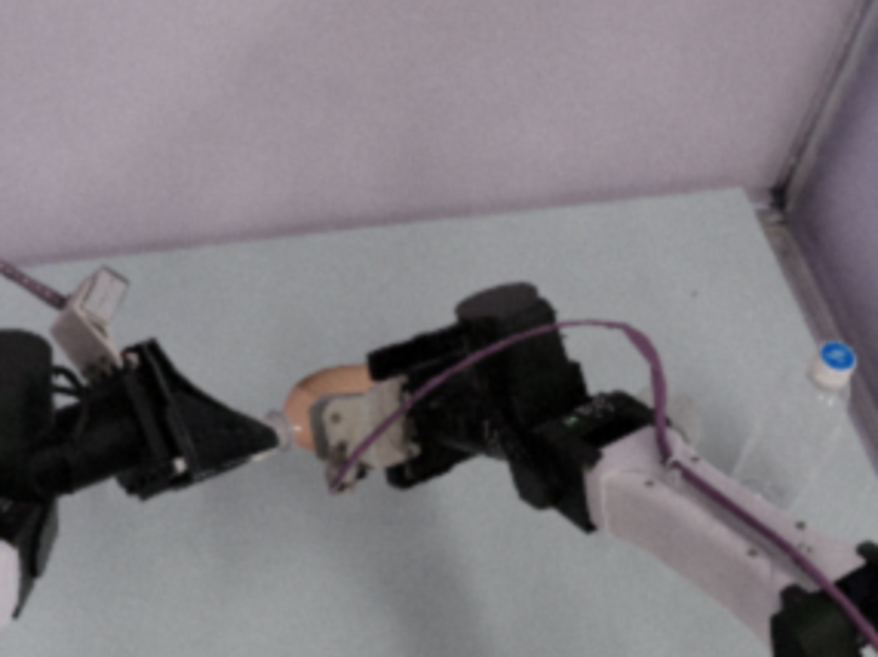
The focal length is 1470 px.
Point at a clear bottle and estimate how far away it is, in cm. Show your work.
Location: (781, 449)
Edge pixels: (753, 420), (831, 452)
Apparent span = sqrt((831 - 753)^2 + (452 - 420)^2) = 84 px
True span ≈ 6.5 cm
Depth = focal length * true span / apparent span = 1470 * 6.5 / 84 = 113.8 cm
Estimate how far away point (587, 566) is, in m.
1.22
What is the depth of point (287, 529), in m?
1.22
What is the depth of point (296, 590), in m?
1.19
